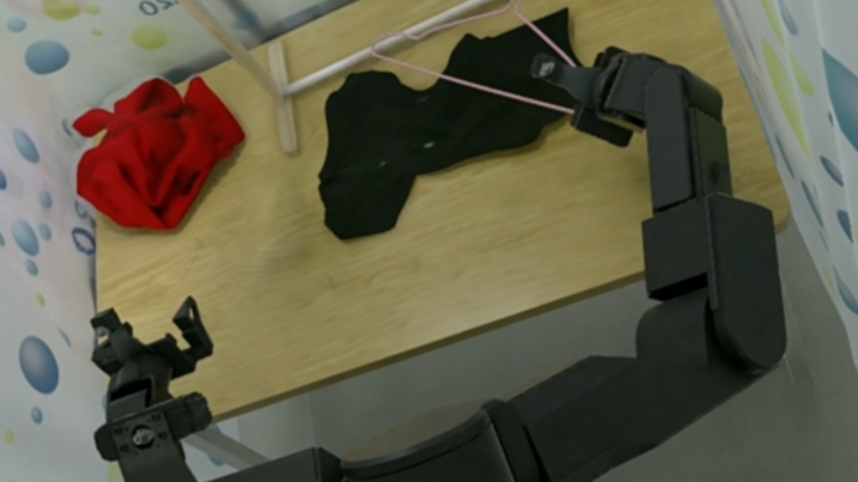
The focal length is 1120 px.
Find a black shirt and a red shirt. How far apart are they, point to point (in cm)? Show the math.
Black shirt: at (359, 202), depth: about 156.4 cm
Red shirt: at (152, 170), depth: about 168.8 cm
Gap across the image: about 31.3 cm
Depth gap = 168.8 - 156.4 = 12.4 cm
Total distance = sqrt(gap across the image^2 + depth gap^2) = sqrt(31.3^2 + 12.4^2) = 33.7 cm
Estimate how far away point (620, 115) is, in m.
1.185
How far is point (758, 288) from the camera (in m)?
1.031
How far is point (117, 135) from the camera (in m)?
1.700
